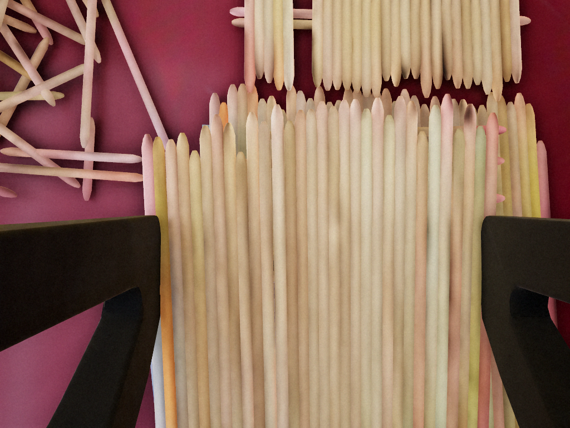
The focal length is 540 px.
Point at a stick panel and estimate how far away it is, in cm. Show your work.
Location: (363, 327)
Opposite edges: (161, 260), (481, 260)
Size in pixels = 481 - 161 = 320 px
Actual size ≈ 5.4 cm
Distance from the camera = focal length * actual size / size in pixels = 540 * 5.4 / 320 = 9.1 cm
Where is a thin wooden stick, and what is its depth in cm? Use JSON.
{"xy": [122, 175], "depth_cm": 10.2}
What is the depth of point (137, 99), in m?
0.107
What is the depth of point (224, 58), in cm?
10.8
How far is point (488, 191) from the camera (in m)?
0.093
